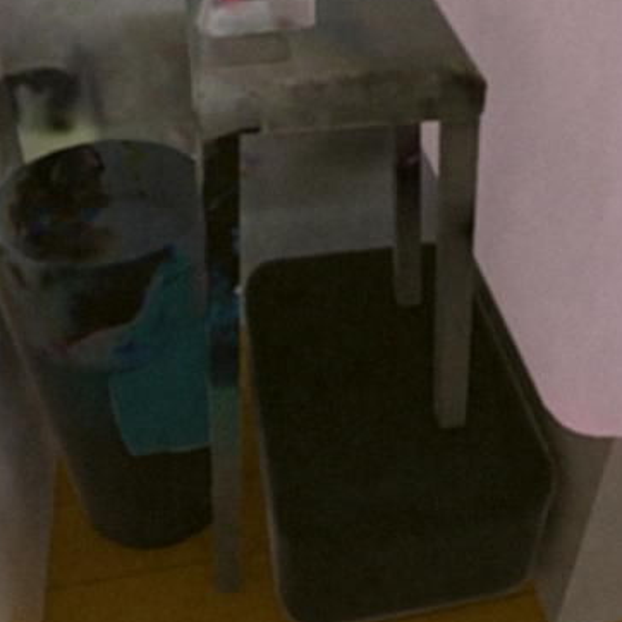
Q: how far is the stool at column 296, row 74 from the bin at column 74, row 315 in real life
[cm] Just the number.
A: 32.9
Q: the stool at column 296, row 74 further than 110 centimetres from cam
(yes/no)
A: no
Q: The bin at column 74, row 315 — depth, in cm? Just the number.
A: 85.0
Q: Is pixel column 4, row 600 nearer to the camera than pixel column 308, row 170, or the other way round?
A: pixel column 4, row 600
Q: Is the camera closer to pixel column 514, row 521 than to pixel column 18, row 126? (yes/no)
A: yes
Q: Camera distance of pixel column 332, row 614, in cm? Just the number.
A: 102.9
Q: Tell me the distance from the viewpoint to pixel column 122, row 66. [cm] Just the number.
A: 111.7
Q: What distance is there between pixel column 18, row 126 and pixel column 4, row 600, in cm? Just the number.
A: 57.5
